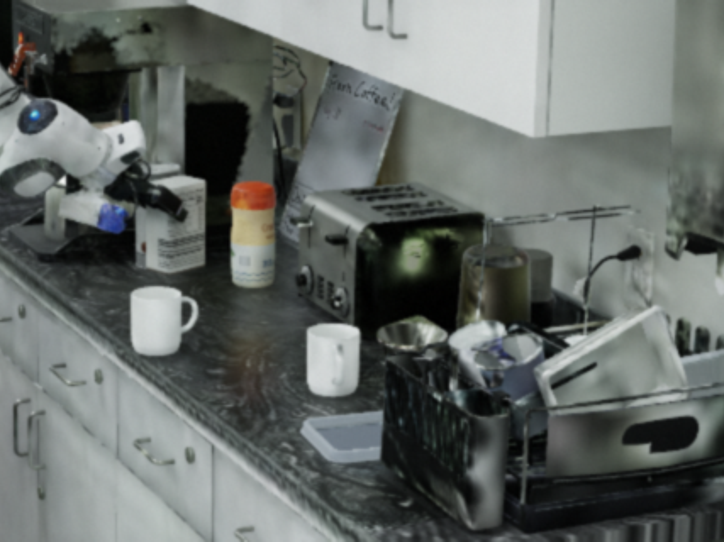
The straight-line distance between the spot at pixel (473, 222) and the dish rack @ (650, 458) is 0.83m.
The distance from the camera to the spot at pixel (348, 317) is 3.55m.
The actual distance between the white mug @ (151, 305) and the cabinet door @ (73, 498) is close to 0.56m.
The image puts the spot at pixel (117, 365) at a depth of 3.51m.
